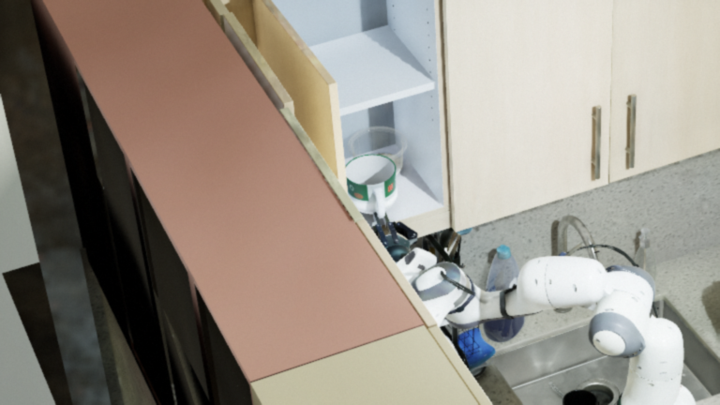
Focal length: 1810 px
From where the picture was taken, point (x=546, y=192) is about 13.9 ft away.
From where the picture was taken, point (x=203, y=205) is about 10.0 ft away.
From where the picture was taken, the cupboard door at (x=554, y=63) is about 13.2 ft away.
